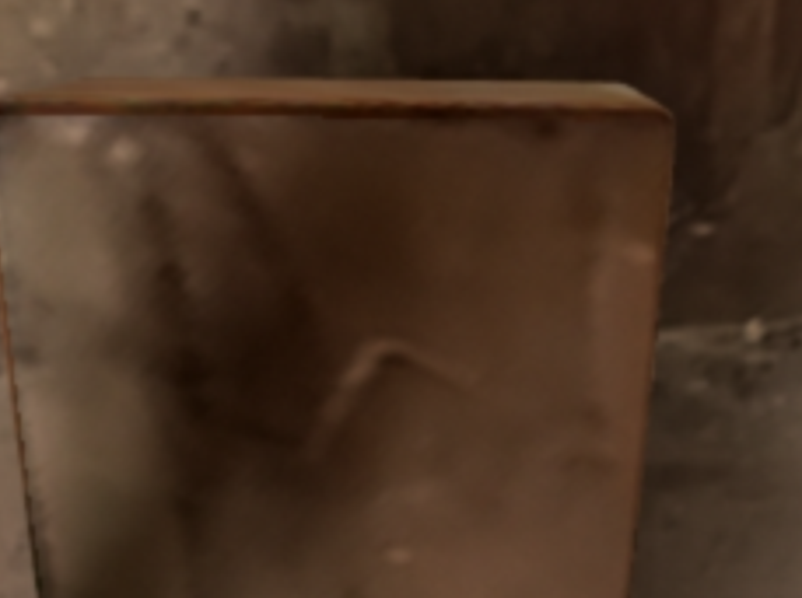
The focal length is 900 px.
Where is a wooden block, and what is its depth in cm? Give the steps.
Location: (260, 365)
Opposite edges: (32, 563), (633, 563)
Size in the image = 633 - 32 = 601 px
Real size ~ 5.8 cm
Distance from the camera = focal length * real size / size in the image = 900 * 5.8 / 601 = 8.7 cm
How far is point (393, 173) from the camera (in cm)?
7.6
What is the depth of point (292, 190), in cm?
7.7
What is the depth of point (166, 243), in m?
0.079
